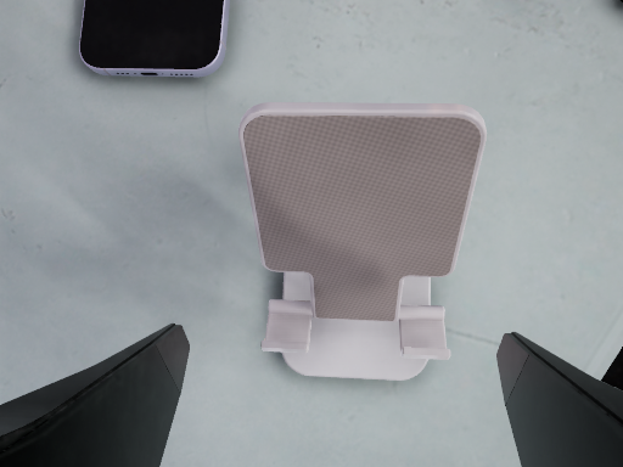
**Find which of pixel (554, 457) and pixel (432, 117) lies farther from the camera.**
pixel (432, 117)

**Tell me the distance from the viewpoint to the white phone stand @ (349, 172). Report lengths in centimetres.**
14.8 cm

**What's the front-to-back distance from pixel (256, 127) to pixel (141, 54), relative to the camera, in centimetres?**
11.7 cm

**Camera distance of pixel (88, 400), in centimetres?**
9.8 cm

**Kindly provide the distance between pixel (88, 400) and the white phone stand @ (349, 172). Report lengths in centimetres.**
8.5 cm

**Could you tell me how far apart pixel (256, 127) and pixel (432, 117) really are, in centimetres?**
4.4 cm

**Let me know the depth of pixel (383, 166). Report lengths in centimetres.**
14.6 cm

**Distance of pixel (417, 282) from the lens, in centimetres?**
23.4 cm

